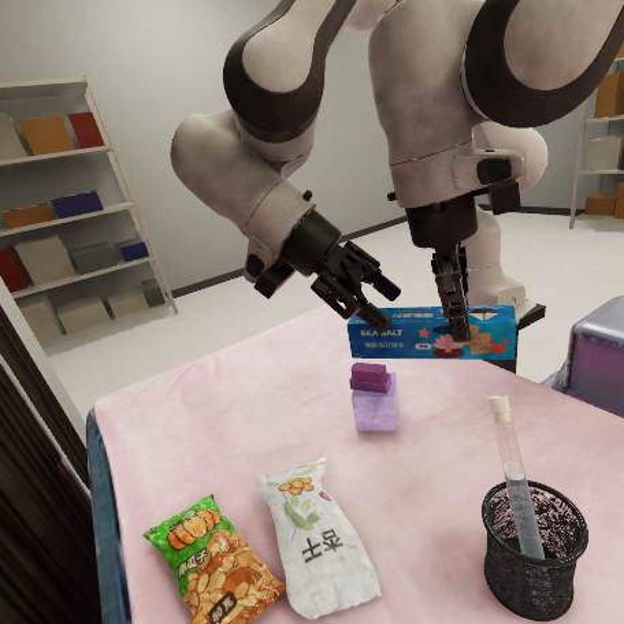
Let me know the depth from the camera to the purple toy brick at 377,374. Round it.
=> about 59cm
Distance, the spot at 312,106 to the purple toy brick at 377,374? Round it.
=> about 38cm
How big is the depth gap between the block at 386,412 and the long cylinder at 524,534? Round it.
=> about 25cm
